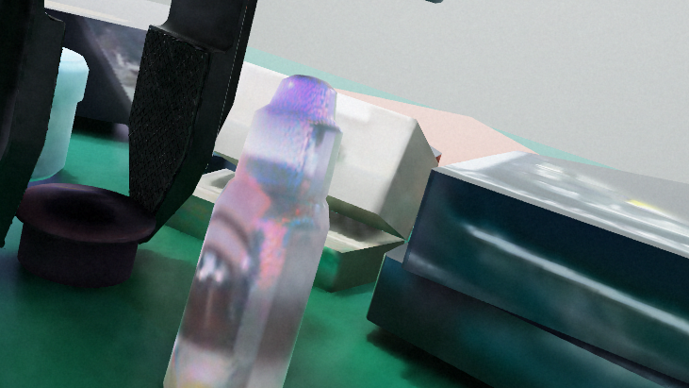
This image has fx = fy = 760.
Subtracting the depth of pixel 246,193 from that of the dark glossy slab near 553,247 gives 1 inch.
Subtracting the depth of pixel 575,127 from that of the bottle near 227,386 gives -49 inches.
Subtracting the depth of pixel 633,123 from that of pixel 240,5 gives -45 inches.
